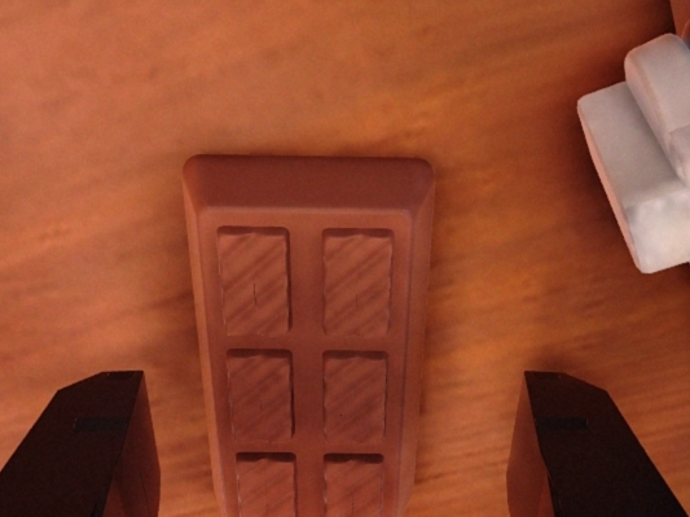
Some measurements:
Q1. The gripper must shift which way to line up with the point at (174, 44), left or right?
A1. Left

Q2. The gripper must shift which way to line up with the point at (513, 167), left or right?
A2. Right

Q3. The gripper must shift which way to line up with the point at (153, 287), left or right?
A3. Left

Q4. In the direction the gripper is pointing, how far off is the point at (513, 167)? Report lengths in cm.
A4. 1.6 cm

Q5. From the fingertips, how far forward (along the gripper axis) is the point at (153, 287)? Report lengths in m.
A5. 0.016 m

